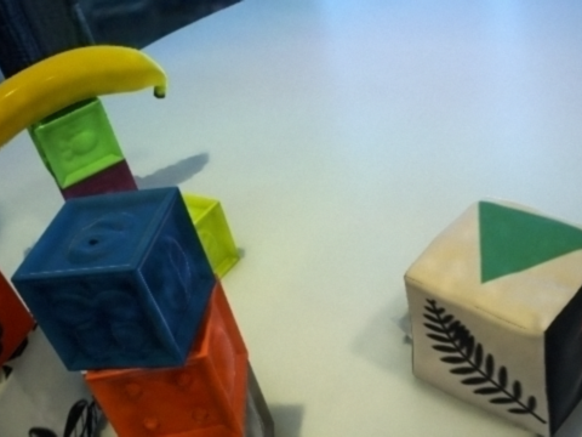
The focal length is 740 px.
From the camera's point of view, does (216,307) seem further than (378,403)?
No

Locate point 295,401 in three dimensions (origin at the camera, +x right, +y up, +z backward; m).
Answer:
(0.002, -0.102, -0.416)

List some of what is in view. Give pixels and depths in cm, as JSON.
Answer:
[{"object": "green block", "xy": [61, 134], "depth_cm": 55.9}, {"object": "dark blue block", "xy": [130, 283], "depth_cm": 28.1}]

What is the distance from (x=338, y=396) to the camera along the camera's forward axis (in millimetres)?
411

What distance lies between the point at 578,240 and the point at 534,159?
0.215 m

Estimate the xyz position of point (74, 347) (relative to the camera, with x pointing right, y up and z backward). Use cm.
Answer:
(-9.1, -5.4, -31.0)

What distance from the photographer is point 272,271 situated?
0.517 metres

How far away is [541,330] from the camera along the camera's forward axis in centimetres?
31.2

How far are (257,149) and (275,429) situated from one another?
0.317 metres

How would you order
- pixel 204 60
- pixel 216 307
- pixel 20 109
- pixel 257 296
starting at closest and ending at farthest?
pixel 216 307
pixel 257 296
pixel 20 109
pixel 204 60

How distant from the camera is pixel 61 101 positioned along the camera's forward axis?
548 millimetres

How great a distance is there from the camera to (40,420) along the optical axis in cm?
38.3

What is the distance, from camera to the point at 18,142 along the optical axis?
81.0 cm

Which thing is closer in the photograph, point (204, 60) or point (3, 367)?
point (3, 367)

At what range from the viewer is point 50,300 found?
0.294 m

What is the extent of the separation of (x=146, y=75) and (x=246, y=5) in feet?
1.526

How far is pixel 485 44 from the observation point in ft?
2.395

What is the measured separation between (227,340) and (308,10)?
2.191ft
